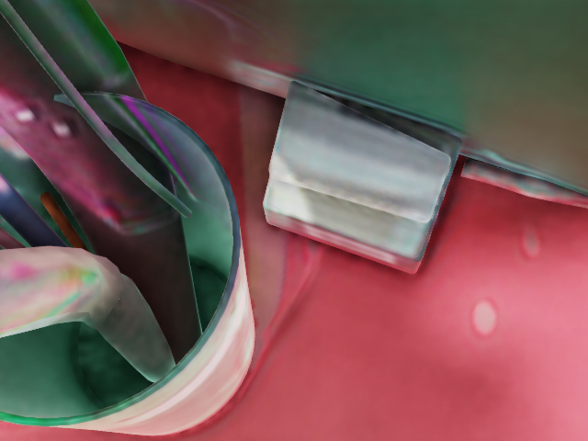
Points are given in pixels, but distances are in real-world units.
The direct distance between point (376, 299) and point (220, 117) works out to 79 millimeters.
The slim box @ (337, 143) has a depth from the camera of 228 millimeters.
The camera sees point (220, 117) at a depth of 257 millimeters.
The actual distance between point (73, 378) and the slim box @ (337, 143) is close to 103 millimeters.
From the lens, point (532, 377) is about 226 millimeters away.
Looking through the camera, point (376, 299) is about 235 millimeters away.
The depth of point (165, 24) is 234 millimeters.
When point (233, 257) and point (73, 378) are compared by camera distance, the farther is point (73, 378).
